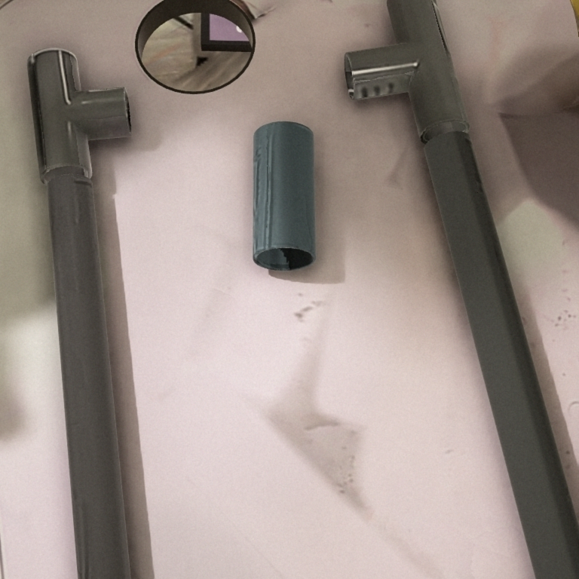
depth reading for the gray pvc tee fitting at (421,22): 65.8 cm
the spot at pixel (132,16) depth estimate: 69.6 cm
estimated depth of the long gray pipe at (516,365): 58.0 cm
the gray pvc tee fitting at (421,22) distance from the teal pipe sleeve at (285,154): 12.9 cm
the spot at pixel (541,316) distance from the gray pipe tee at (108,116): 28.5 cm
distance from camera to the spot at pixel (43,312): 62.0 cm
